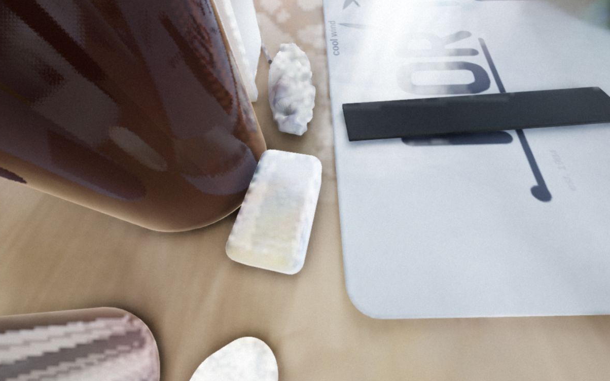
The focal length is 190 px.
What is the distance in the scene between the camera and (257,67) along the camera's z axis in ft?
0.470

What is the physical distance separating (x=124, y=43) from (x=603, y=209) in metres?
0.171

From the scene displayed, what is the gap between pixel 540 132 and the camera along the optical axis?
0.099 metres

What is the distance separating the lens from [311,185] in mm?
72

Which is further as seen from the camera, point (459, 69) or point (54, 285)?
point (459, 69)

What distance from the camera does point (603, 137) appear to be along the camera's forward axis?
0.312 ft

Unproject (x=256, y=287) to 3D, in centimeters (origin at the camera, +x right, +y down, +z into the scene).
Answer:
(-1.9, 3.9, 7.6)

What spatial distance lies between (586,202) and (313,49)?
18.0 cm

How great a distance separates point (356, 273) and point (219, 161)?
64 mm

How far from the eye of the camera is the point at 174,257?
8.3 centimetres

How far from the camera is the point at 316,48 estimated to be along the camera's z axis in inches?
5.95

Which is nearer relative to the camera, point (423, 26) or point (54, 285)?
point (54, 285)

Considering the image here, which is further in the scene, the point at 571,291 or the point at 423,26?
the point at 423,26

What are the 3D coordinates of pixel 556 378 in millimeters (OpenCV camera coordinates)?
(83, 62, 57)

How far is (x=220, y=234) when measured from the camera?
87 mm

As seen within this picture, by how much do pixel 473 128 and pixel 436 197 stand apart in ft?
0.158

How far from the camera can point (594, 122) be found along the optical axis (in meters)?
0.097
